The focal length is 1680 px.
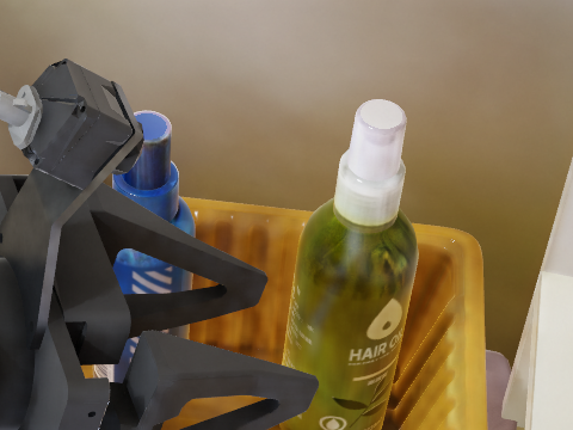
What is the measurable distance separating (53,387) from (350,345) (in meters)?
0.19

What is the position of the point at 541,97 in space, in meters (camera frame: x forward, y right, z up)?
(0.894, 0.136, 0.063)

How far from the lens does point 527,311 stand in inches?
39.71

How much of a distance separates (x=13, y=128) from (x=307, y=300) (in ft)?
0.68

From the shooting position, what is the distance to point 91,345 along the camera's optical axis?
1.690ft

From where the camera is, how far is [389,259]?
2.098ft

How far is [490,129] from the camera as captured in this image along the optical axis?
91.6 cm

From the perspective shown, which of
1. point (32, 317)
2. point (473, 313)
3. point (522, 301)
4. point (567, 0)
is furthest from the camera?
point (522, 301)

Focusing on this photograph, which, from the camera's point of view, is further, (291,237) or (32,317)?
(291,237)

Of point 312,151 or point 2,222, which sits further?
point 312,151

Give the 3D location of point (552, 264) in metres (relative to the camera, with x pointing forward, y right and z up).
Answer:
(0.678, 0.108, -0.020)

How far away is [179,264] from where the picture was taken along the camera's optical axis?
0.58 metres

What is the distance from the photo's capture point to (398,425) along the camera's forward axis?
737mm

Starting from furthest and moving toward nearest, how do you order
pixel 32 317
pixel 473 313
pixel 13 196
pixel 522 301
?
pixel 522 301 → pixel 473 313 → pixel 13 196 → pixel 32 317

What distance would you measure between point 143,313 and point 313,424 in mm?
139

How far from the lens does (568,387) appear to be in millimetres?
639

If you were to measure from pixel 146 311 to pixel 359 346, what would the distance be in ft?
0.36

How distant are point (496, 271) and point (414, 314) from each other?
9.84 inches

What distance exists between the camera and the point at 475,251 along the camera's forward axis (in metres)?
0.73

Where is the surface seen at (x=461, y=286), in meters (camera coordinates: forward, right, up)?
(0.714, 0.075, -0.030)

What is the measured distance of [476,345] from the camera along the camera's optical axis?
2.266 ft

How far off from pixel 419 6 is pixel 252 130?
134 millimetres

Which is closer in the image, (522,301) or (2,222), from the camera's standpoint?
(2,222)
